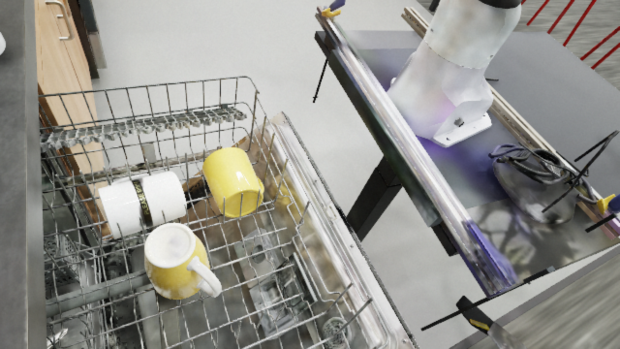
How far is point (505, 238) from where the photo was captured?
19.85 inches

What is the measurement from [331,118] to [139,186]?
1346 mm

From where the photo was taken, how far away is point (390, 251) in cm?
137.8

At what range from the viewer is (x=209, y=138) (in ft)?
5.02

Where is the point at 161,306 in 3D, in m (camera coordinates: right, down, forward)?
(-0.250, 0.222, 0.574)

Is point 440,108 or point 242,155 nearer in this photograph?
point 440,108

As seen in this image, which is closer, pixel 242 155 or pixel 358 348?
pixel 358 348

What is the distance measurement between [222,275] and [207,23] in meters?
1.79

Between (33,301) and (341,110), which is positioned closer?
(33,301)

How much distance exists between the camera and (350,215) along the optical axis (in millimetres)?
1018

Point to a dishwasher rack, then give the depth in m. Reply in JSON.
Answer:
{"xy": [132, 281], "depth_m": 0.549}

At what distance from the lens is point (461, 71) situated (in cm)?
51.6

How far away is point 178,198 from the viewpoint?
22.01 inches

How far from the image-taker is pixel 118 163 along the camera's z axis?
1349mm

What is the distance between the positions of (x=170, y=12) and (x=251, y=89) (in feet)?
2.62

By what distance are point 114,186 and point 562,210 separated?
0.70 m

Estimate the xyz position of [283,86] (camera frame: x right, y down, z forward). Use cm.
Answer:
(-14.5, -47.8, 186.3)

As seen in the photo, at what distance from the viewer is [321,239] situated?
0.63 m

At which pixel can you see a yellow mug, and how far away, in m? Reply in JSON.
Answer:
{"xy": [233, 173], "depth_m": 0.584}

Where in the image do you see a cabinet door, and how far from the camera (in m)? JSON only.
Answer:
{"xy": [55, 51], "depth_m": 0.783}
